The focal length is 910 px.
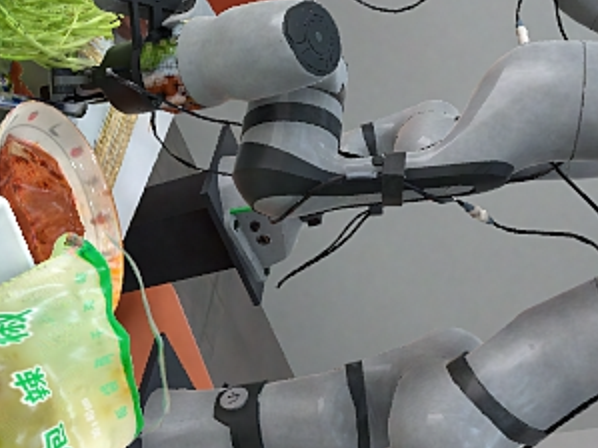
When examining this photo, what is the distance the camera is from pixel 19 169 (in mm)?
831

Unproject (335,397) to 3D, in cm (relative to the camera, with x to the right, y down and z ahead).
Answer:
(3.8, 18.8, 99.1)

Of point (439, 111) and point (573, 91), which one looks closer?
point (573, 91)

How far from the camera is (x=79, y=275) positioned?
0.78 m

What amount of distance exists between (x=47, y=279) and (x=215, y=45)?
0.854 ft

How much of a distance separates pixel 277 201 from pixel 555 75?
26.9 centimetres

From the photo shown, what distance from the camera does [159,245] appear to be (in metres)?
1.55

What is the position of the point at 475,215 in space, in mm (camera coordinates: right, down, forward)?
(182, -9, 984)

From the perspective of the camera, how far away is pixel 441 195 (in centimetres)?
88.6

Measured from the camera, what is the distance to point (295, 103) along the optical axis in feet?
2.86

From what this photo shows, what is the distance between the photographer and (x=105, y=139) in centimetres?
111.5

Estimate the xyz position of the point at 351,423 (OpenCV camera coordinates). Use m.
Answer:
(0.056, 0.215, 0.991)

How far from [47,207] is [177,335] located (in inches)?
42.85

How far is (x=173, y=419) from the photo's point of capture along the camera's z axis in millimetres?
1028

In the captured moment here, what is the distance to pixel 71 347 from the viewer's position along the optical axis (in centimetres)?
77.4

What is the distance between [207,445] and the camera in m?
1.01

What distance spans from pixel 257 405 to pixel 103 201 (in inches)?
11.22

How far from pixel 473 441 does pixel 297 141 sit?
1.072ft

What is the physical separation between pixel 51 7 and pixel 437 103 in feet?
2.33
